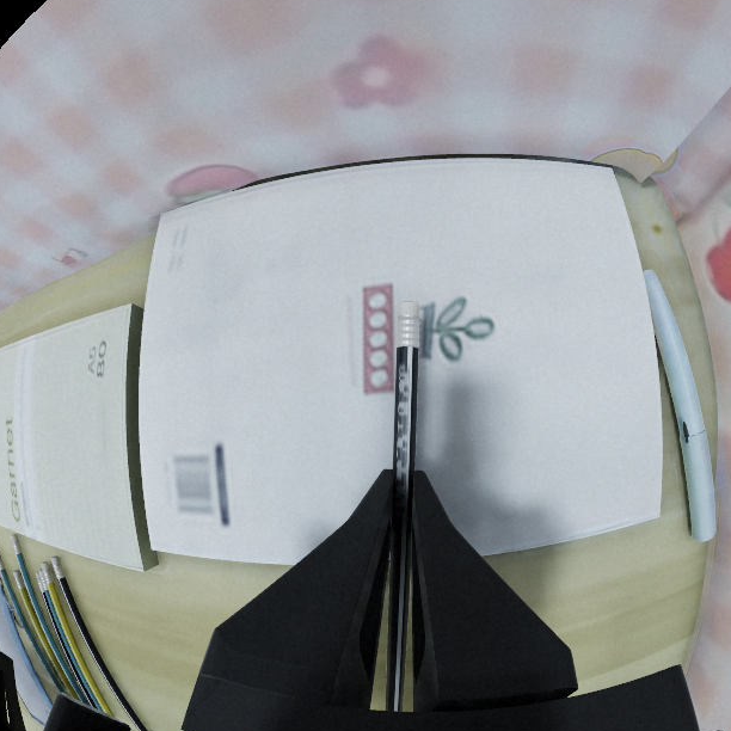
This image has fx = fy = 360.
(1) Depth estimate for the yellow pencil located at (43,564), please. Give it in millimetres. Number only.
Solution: 152
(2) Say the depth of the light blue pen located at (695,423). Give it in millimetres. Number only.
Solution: 113
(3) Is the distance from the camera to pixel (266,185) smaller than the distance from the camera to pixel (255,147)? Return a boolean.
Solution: False
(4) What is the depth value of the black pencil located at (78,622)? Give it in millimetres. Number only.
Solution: 142
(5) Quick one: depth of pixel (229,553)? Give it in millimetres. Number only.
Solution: 132
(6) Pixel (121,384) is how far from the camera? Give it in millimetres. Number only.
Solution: 150
